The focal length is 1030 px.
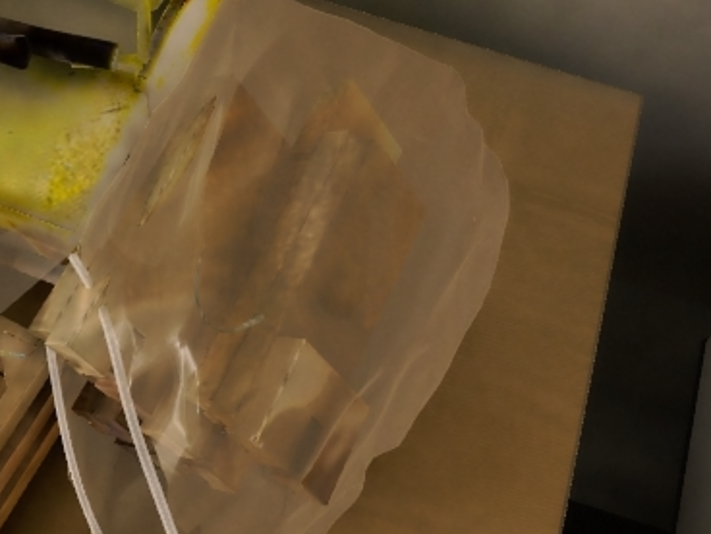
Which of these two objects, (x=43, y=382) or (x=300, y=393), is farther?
(x=43, y=382)

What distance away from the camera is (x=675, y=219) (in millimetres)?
602

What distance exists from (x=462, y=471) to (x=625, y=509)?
0.72 m

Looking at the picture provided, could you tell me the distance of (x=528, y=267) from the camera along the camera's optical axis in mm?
426

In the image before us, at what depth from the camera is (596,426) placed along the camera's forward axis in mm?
888

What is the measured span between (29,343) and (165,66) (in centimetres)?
11.9

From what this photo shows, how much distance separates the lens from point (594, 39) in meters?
0.49

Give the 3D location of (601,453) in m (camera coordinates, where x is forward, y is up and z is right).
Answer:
(0.937, -0.166, 0.219)

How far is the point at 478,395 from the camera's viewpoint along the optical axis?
0.40 m

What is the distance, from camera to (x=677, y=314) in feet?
2.27

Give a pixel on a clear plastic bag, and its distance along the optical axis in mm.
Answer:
(194, 372), 283 mm

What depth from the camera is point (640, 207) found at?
0.60m

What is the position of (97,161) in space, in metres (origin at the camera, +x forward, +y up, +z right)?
(0.351, 0.036, -0.089)

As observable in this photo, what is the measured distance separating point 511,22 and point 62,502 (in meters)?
0.30

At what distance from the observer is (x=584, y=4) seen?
0.48 m

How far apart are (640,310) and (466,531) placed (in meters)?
0.36
